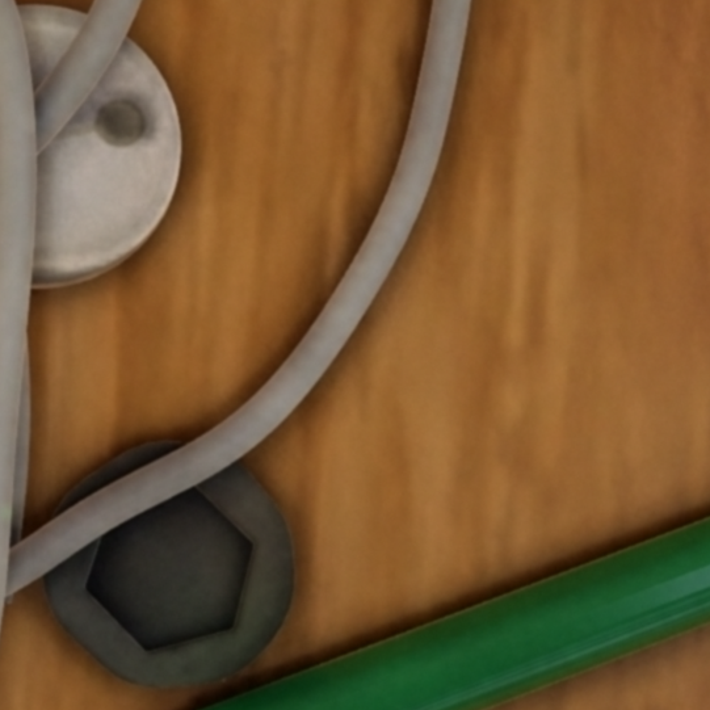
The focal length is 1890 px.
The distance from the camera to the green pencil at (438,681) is 200mm.
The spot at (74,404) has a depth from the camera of 210mm.
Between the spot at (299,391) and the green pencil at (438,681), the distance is 34mm.
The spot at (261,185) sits 215mm from the camera.
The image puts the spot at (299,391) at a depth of 200mm.
